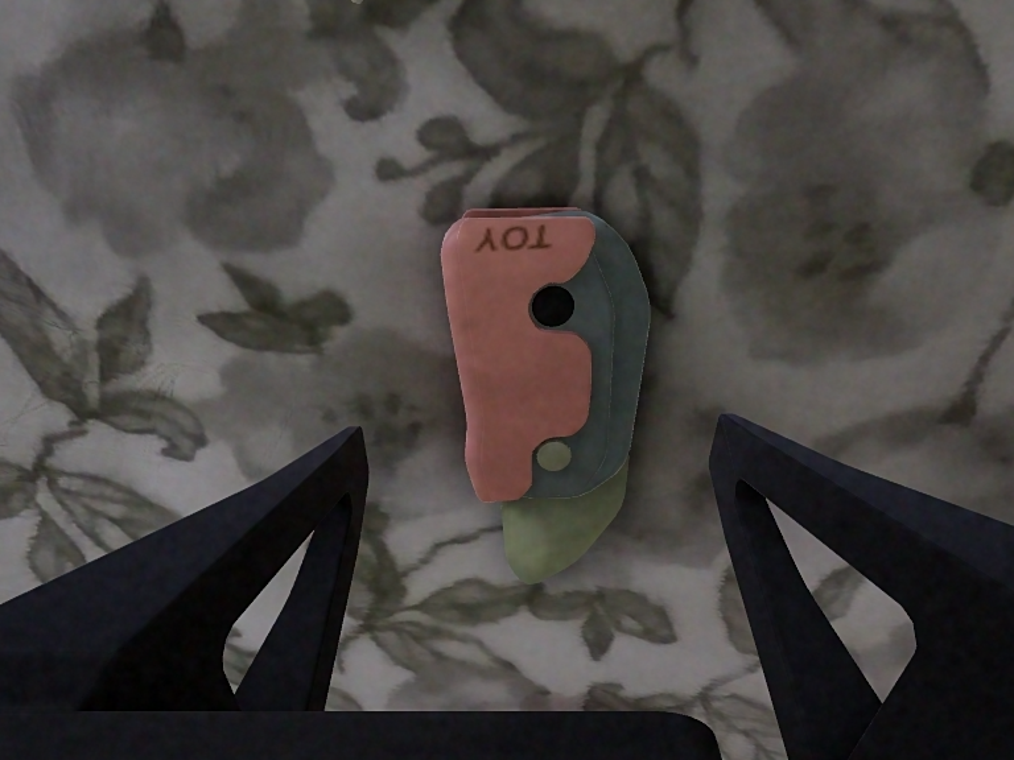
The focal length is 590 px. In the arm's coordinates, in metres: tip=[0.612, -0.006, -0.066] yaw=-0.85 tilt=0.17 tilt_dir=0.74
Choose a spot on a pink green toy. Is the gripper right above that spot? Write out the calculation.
Pink green toy: at (540, 347)
Where the gripper would land: (535, 414)
Gap right in the picture ~ 0.002 m
Gap up in the picture ~ 0.017 m
Picture right, in the arm's axes = (cos(yaw), sin(yaw)) = (cos(-0.85), sin(-0.85)) = (0.660, -0.751)
Picture up, in the arm's axes = (-sin(yaw), cos(yaw)) = (0.751, 0.660)
Move = gap right * picture right + gap up * picture up = 0.002 * (0.660, -0.751) + 0.017 * (0.751, 0.660) = (0.014, 0.010) m
Goal = tip + move = (0.612, -0.006) + (0.014, 0.010) = (0.626, 0.004) m
Length of the move = sqrt(0.014**2 + 0.010**2) = 0.017 m
Lined up (within 0.02 m)? 0.017 < 0.02, so yes
